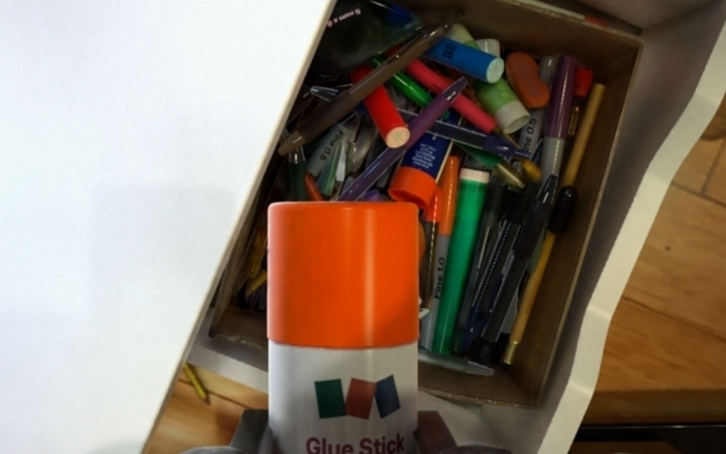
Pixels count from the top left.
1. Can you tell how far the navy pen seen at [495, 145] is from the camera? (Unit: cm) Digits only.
53.7
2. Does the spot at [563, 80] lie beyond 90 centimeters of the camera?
Nope
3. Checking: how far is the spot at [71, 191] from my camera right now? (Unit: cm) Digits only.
21.1
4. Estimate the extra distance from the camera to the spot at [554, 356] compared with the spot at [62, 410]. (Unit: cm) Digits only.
31.4
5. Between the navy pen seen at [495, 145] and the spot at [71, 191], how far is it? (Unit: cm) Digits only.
36.2
